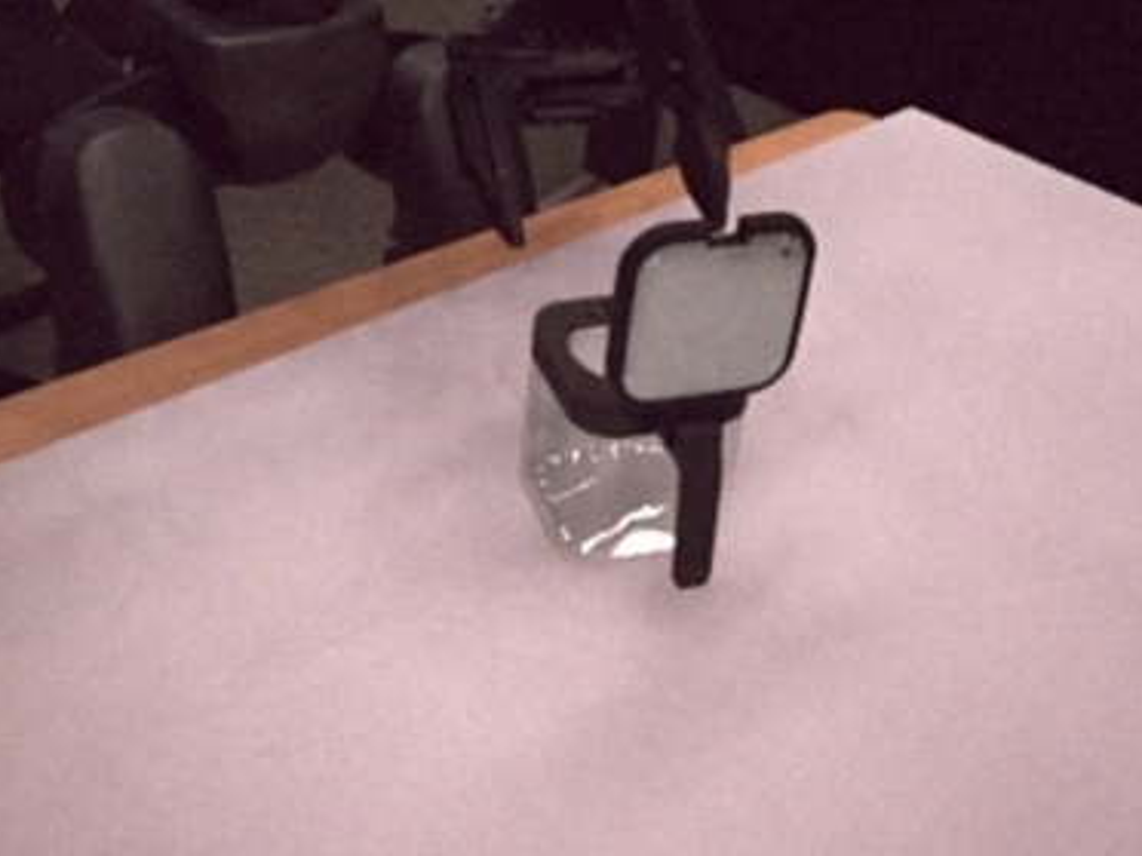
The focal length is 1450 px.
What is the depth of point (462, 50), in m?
0.58
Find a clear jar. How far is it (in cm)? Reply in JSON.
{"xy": [618, 412], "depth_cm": 52.8}
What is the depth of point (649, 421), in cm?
53.4
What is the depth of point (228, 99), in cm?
81.5
